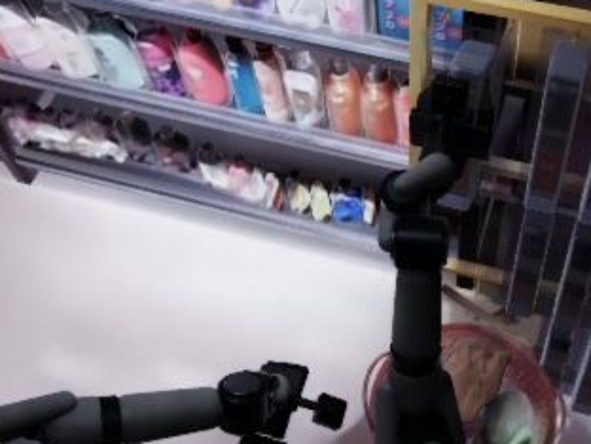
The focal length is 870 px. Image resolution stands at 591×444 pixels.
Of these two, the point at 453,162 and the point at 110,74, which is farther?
the point at 110,74

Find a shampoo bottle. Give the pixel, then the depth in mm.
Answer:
(383, 120), 1624 mm

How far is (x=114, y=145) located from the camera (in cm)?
216.5

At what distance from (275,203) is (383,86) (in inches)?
22.68

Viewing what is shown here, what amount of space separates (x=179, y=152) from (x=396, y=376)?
1.17 m

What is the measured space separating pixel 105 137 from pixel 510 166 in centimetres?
114.4

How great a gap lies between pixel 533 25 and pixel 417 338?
531 mm

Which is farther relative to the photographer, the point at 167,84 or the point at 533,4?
the point at 167,84

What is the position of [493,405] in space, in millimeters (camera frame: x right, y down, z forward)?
(370, 344, 1617)

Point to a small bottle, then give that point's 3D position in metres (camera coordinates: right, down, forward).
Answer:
(213,167), at (-0.189, -0.126, 2.068)

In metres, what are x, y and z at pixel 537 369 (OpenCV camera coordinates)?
(0.454, 0.278, 1.615)

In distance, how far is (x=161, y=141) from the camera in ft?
6.87

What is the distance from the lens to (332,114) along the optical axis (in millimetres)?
1671

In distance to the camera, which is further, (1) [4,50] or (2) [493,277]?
(1) [4,50]

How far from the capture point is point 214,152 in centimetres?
204.2

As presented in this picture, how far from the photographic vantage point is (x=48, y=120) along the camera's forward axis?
2.16 metres

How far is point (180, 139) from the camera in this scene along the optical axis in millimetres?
2088

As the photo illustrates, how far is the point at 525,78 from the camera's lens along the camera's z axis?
4.465 feet

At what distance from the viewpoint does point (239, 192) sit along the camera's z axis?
209.3 centimetres
